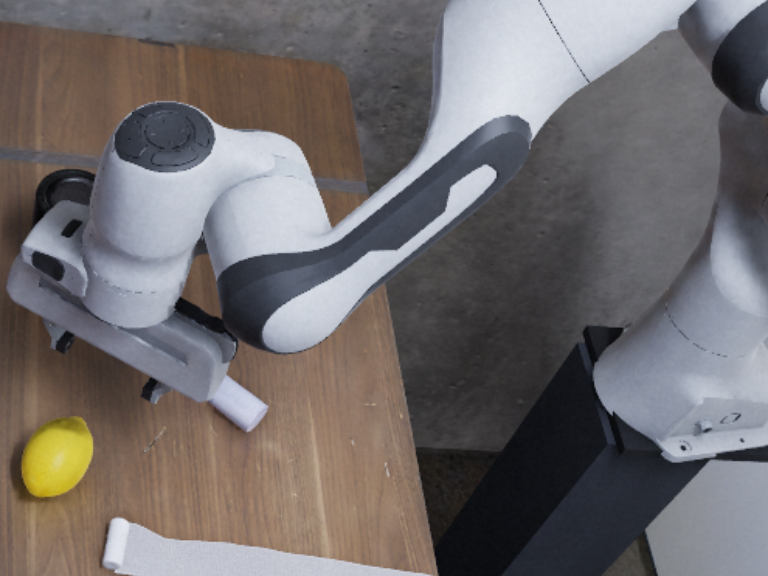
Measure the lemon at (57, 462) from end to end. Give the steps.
Real span ≈ 7.2 cm
Edges: (57, 418), (57, 495)
Span in pixels = 495 - 418 = 77 px
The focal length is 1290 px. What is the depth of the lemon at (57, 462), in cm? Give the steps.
Depth = focal length * real span / span in pixels = 1290 * 7.2 / 77 = 120.6 cm
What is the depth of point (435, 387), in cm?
230.1
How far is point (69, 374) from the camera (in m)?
1.297
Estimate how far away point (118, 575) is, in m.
1.182
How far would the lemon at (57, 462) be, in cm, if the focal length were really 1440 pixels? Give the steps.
Depth = focal length * real span / span in pixels = 1440 * 7.2 / 77 = 134.6 cm
